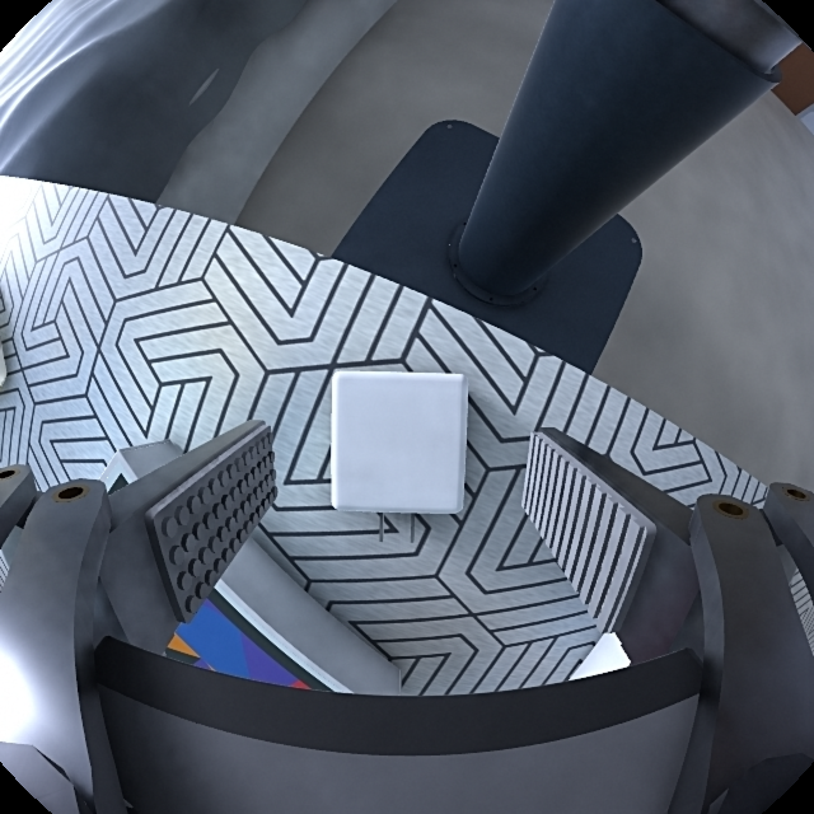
Query: Right or left: which way to slide the gripper toward the spot at (517, 482)?
Result: My answer: right.
Query: How much reach is still needed along the approach axis to get level with the white charger at pixel (408, 468)?
Result: Around 2.6 centimetres forward.
Query: In this image, is the spot at (482, 452) less than 12 centimetres from the tips of the fingers? Reply YES or NO.
Result: YES.
Query: Give the fingertip-relative position of the spot at (658, 96), gripper frame.
Result: It's 15.1 centimetres right, 19.0 centimetres up and 6.3 centimetres forward.
